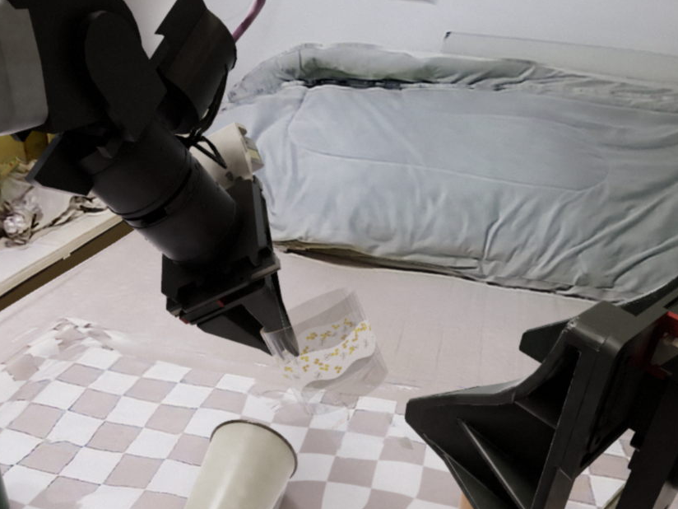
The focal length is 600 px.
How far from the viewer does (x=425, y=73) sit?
140.0cm

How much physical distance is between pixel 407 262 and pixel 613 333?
1.029 metres

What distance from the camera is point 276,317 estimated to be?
1.331ft

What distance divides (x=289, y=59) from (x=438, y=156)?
0.464 meters

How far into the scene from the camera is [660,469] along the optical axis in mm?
182

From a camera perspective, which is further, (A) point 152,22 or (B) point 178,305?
(B) point 178,305

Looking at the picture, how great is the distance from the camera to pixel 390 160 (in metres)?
1.206

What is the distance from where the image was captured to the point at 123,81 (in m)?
0.286

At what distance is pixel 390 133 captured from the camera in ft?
4.095

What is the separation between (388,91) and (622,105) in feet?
1.651

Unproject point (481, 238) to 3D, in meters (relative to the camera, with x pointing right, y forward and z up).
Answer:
(0.277, 1.144, 0.031)

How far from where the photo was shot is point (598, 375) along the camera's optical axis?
0.156 m

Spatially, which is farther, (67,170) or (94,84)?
(67,170)

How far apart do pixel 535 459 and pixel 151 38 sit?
28.2cm

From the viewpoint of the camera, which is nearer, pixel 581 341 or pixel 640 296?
pixel 581 341

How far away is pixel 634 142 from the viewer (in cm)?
122.2

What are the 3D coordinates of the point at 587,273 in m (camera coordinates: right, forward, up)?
(0.476, 1.116, -0.035)

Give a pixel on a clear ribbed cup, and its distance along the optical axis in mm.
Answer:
(341,354), 397 mm
